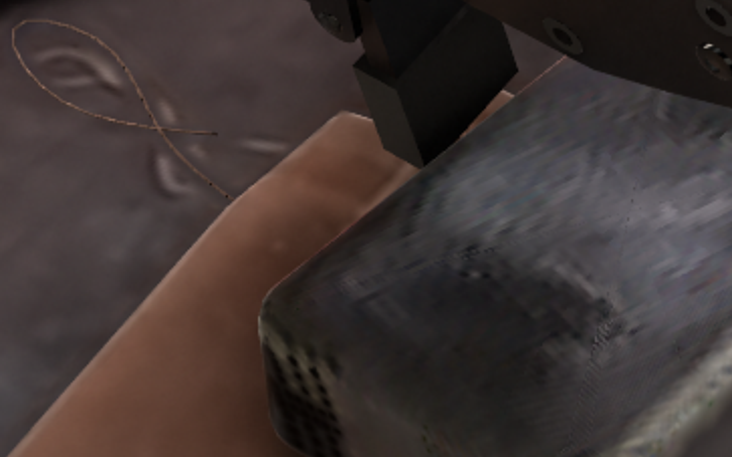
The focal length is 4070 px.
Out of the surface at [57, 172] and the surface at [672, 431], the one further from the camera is the surface at [57, 172].
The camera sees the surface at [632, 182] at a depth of 47.0cm.
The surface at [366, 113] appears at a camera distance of 51.8cm.
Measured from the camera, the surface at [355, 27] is 46.6cm away.
